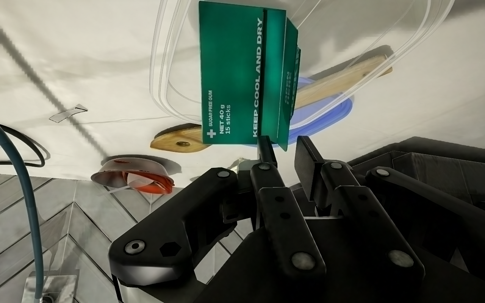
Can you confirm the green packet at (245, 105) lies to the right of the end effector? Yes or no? no
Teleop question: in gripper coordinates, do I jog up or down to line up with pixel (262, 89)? up
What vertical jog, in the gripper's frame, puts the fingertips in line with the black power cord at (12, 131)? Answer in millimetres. down 61 millimetres
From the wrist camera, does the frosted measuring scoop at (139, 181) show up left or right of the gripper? left
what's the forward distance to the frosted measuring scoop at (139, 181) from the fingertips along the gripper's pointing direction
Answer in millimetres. 302 millimetres
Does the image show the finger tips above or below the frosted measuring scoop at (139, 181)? above
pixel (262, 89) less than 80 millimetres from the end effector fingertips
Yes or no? yes
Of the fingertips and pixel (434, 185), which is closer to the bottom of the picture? pixel (434, 185)
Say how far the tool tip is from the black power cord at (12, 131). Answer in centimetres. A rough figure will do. 36 centimetres
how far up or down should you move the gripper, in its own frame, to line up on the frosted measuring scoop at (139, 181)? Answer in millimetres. down 207 millimetres
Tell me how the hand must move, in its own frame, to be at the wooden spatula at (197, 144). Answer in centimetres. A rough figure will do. left 8 centimetres, down 8 centimetres, forward 20 centimetres
